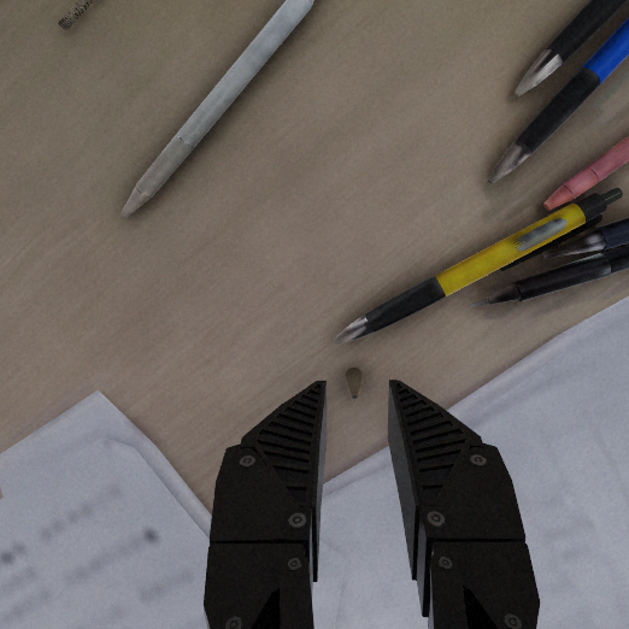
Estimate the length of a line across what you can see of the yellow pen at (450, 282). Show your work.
Physical span ≈ 14.6 cm
Endpoints: (335, 343), (622, 193)
Span in pixels = √((622 − 335)² + (343 − 193)²) = 324 px
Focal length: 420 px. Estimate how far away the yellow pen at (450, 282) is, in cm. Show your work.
Depth = focal length × physical span ÷ span in pixels = 420 × 14.6 ÷ 324 = 18.9 cm
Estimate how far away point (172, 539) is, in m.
0.23
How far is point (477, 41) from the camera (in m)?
0.18
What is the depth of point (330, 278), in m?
0.21
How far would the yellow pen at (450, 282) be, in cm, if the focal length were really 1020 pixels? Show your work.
Depth = focal length × physical span ÷ span in pixels = 1020 × 14.6 ÷ 324 = 46.0 cm
